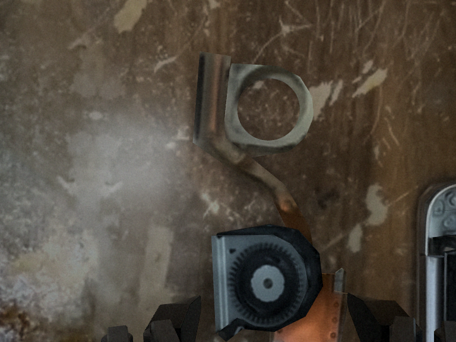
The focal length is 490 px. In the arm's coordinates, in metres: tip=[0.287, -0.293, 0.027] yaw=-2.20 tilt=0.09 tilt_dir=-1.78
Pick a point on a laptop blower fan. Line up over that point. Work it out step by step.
Laptop blower fan: pixel (252, 281)
Spot straight below the gripper: (268, 289)
Gap right in the image ≈ -0.008 m
Gap up in the image ≈ 0.004 m
Image right, in the arm's axes = (cos(yaw), sin(yaw)) = (cos(-2.20), sin(-2.20)) = (-0.589, -0.808)
Image up, in the arm's axes = (-sin(yaw), cos(yaw)) = (0.808, -0.589)
Move = gap right * image right + gap up * image up = -0.008 * (-0.589, -0.808) + 0.004 * (0.808, -0.589) = (0.008, 0.004) m
New position = tip + move = (0.287, -0.293) + (0.008, 0.004) = (0.295, -0.289) m
Distance to move = sqrt(0.008^2 + 0.004^2) = 0.009 m
Lined up before moving (within 0.02 m)? 0.009 < 0.02, so yes
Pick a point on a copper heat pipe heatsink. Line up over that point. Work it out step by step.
Copper heat pipe heatsink: pixel (209, 132)
Spot straight below the gripper: (268, 289)
Gap right in the image ≈ -0.027 m
Gap up in the image ≈ 0.080 m
Image right, in the arm's axes = (cos(yaw), sin(yaw)) = (cos(-2.20), sin(-2.20)) = (-0.589, -0.808)
Image up, in the arm's axes = (-sin(yaw), cos(yaw)) = (0.808, -0.589)
Move = gap right * image right + gap up * image up = -0.027 * (-0.589, -0.808) + 0.080 * (0.808, -0.589) = (0.081, -0.025) m
New position = tip + move = (0.287, -0.293) + (0.081, -0.025) = (0.368, -0.318) m
Distance to move = sqrt(0.081^2 + (-0.025)^2) = 0.085 m
Lined up before moving (within 0.02 m)? 0.085 >= 0.02, so no
